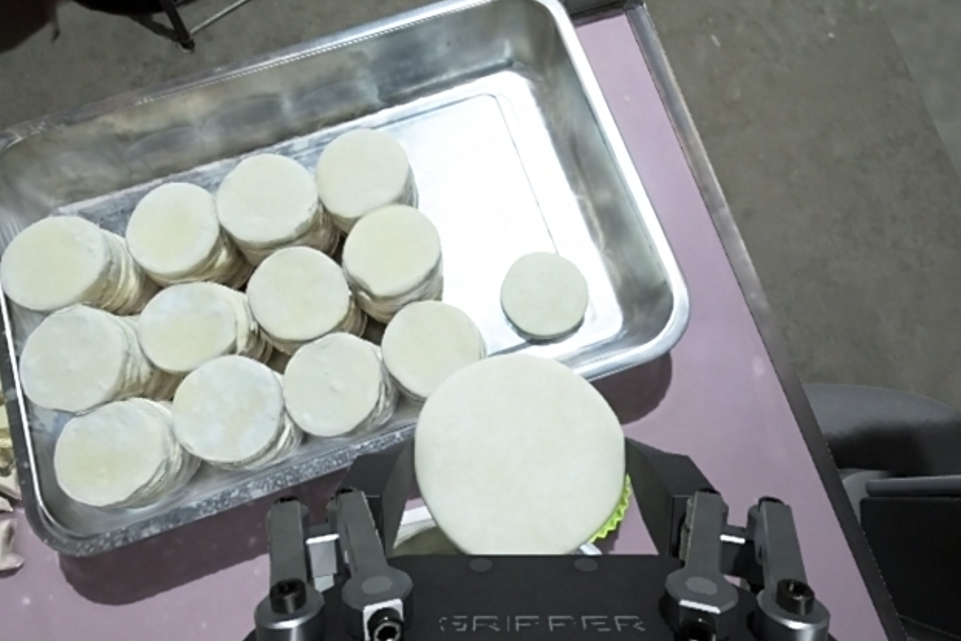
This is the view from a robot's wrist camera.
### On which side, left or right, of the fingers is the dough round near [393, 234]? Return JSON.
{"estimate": "left"}

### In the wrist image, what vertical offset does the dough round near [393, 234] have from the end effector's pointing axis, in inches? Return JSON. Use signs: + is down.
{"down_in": -2.8}

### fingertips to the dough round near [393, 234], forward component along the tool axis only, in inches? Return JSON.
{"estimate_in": 8.9}

